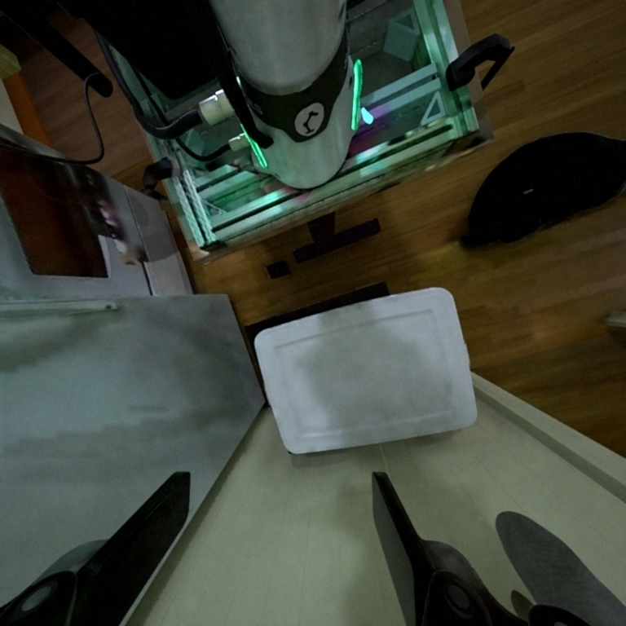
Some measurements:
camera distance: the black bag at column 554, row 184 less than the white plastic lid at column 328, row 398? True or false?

false

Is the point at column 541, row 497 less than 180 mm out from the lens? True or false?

false

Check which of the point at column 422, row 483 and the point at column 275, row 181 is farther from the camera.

the point at column 422, row 483

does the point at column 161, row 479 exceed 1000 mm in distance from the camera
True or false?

false

